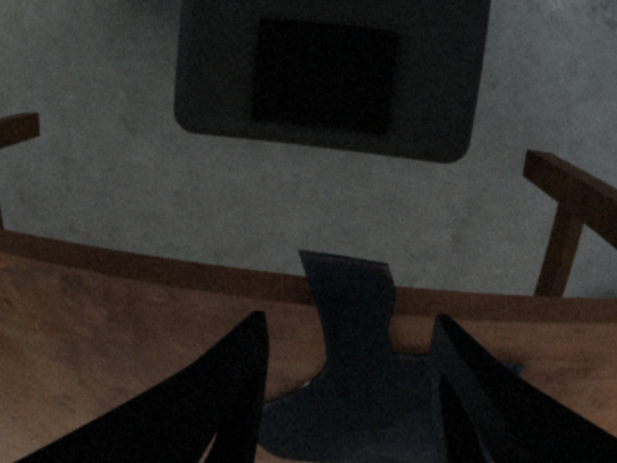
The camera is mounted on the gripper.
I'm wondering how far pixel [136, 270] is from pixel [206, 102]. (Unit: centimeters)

52.6 cm

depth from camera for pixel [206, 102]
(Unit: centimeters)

61.9 cm

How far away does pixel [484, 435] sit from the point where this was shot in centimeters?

6.4 cm

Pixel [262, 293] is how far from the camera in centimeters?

13.8 cm

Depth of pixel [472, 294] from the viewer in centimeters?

14.5 cm

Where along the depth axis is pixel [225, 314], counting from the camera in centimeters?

13.8 cm

